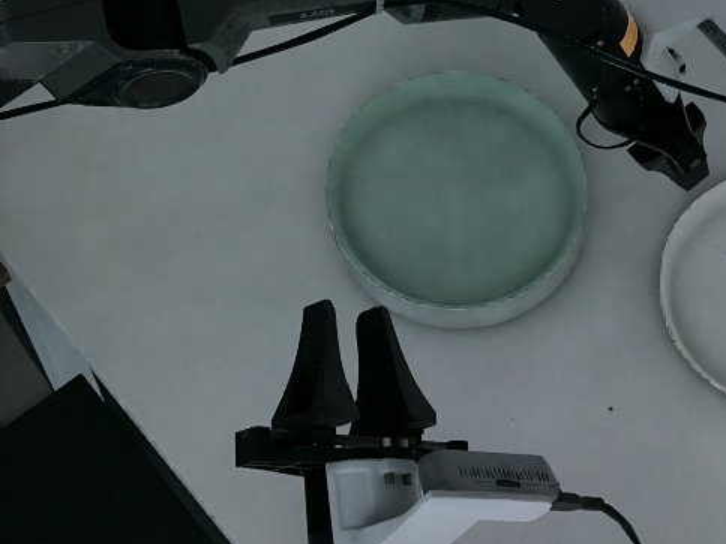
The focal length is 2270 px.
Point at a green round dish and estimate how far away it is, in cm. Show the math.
Pixel: (494, 215)
Endpoints: (330, 158), (581, 221)
Size in pixels = sqrt((581 - 330)**2 + (221 - 158)**2) = 259 px
Physical size ~ 18.4 cm
Depth = focal length * physical size / size in pixels = 2270 * 18.4 / 259 = 161.3 cm
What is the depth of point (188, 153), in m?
1.653
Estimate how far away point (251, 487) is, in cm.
155.8
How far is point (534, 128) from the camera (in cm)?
163.5
